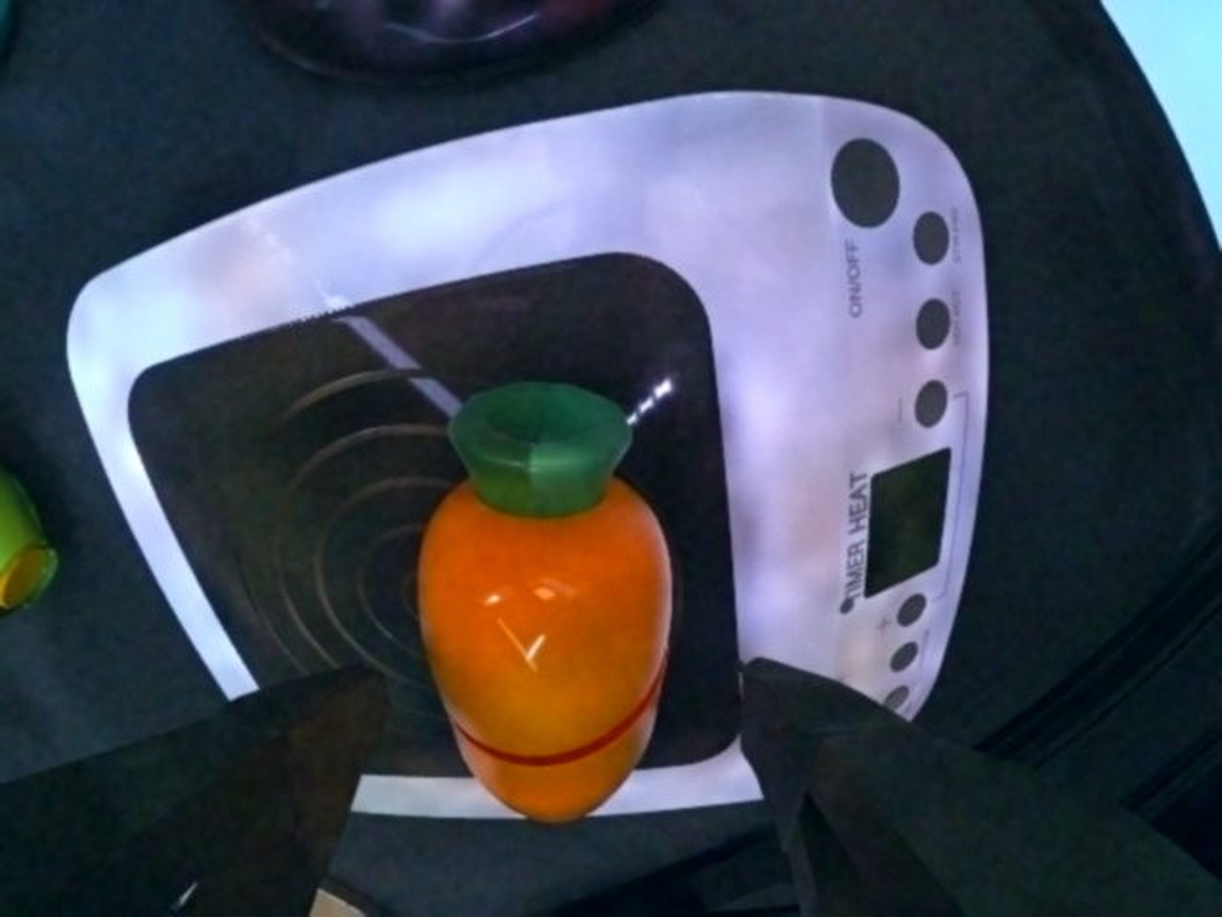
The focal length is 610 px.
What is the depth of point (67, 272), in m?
0.114
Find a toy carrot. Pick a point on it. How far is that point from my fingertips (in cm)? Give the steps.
Where the fingertips would meet: at (555, 671), depth: about 9.1 cm
Toy carrot: at (524, 667), depth: about 6.8 cm
Forward = object depth - fingertip depth = 6.8 - 9.1 = -2.3 cm
Right of the fingertips: about -0.1 cm
Down from the fingertips: about -0.9 cm
Straight-line distance = sqrt(forward^2 + right^2 + down^2) = sqrt((-2.3)^2 + (-0.1)^2 + (-0.9)^2) = 2.5 cm
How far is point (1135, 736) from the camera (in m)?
0.194
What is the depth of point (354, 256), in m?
0.084
